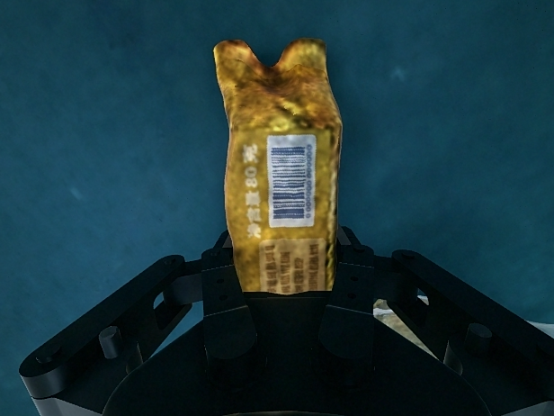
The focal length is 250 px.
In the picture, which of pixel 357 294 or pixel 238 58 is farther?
pixel 238 58

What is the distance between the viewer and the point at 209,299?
75mm

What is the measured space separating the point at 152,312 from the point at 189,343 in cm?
3.2

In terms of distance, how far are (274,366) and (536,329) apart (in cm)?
6.9

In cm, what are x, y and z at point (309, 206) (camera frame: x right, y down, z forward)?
(1.4, -0.1, 10.7)

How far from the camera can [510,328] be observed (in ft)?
0.221

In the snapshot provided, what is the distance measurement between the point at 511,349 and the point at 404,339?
0.079 ft

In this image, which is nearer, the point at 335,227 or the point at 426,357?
the point at 426,357

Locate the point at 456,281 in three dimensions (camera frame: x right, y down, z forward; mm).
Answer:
(62, 25, 87)

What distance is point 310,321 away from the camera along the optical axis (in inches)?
2.89

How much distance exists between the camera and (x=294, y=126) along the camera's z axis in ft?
0.324

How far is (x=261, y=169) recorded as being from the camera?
102 millimetres

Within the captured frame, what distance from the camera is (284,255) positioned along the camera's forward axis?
11.4 centimetres

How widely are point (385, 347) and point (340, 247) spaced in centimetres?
5.7

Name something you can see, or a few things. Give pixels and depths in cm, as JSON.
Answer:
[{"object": "gold wrapped snack packet", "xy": [299, 203], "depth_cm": 10.6}]

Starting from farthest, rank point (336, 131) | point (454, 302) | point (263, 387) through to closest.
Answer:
1. point (336, 131)
2. point (454, 302)
3. point (263, 387)

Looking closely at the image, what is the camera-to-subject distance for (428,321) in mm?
88

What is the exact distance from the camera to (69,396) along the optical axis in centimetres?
6.2
